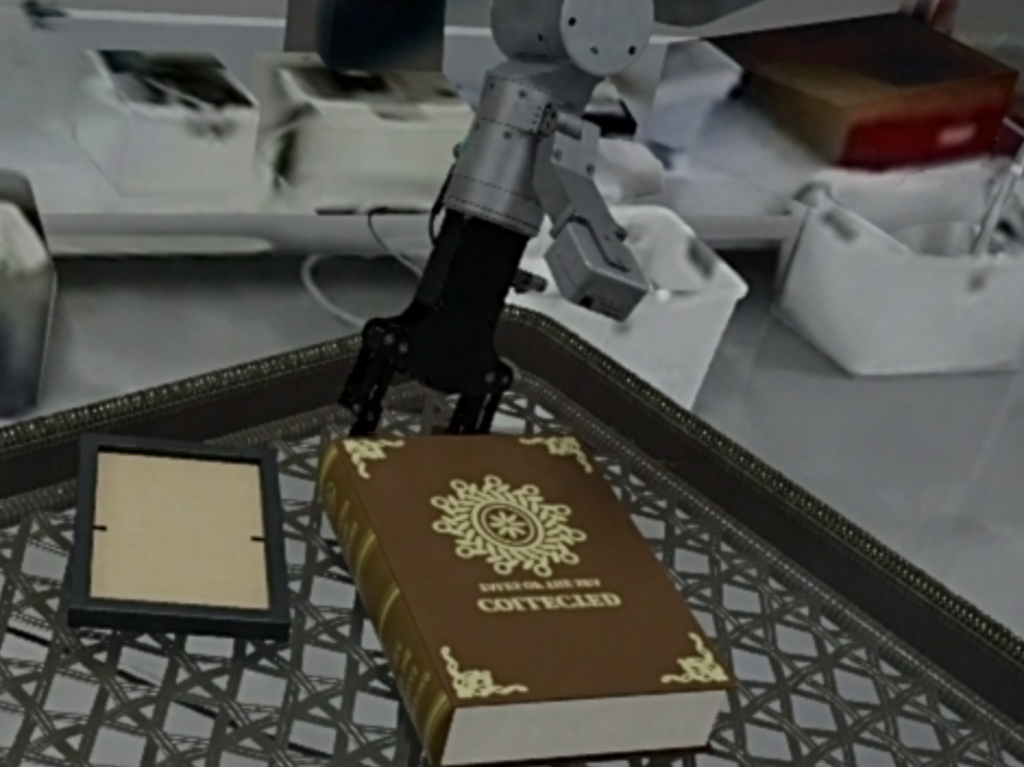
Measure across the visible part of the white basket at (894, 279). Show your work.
Physical span ≈ 34.6 cm
Edges: (909, 174), (1002, 370)
Span in pixels = √((1002 − 909)² + (370 − 174)²) = 217 px
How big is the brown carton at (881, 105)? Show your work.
Physical span ≈ 62.1 cm
Edges: (647, 137), (1014, 87)
Span in pixels = √((1014 − 647)² + (137 − 87)²) = 370 px
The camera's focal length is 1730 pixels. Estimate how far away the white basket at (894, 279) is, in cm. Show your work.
Depth = focal length × physical span ÷ span in pixels = 1730 × 34.6 ÷ 217 = 275.8 cm
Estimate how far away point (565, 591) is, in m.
0.874
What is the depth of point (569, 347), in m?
1.188
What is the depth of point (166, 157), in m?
2.264
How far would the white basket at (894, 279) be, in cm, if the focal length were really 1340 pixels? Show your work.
Depth = focal length × physical span ÷ span in pixels = 1340 × 34.6 ÷ 217 = 213.7 cm
